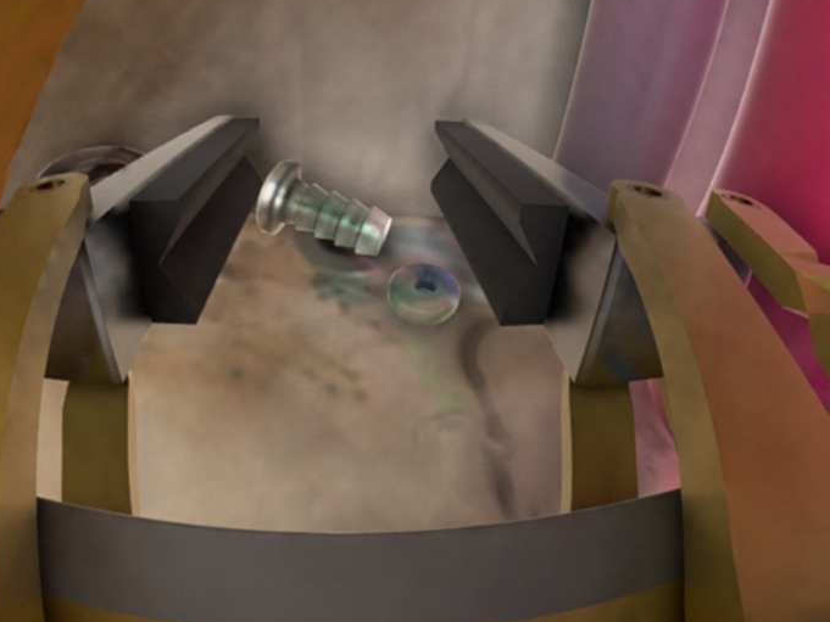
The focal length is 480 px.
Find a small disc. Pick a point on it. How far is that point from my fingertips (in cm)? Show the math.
Where the fingertips would meet: pixel (347, 152), depth ≈ 12.9 cm
Small disc: pixel (433, 287), depth ≈ 12.0 cm
Forward = object depth − fingertip depth = 12.0 − 12.9 = -0.9 cm
Right of the fingertips ≈ 2.2 cm
Down from the fingertips ≈ 3.6 cm
Total distance = √(forward² + right² + down²) = √((-0.9)² + 2.2² + 3.6²) = 4.3 cm
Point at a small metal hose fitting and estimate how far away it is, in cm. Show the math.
Location: (274, 212)
Opposite edges: (261, 189), (385, 239)
Span in pixels = √((385 − 261)² + (239 − 189)²) = 134 px
Physical span ≈ 3.5 cm
Distance = focal length × physical span / span in pixels = 480 × 3.5 / 134 = 12.5 cm
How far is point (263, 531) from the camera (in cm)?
1.9
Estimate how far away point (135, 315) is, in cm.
6.3
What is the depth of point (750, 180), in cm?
6.3
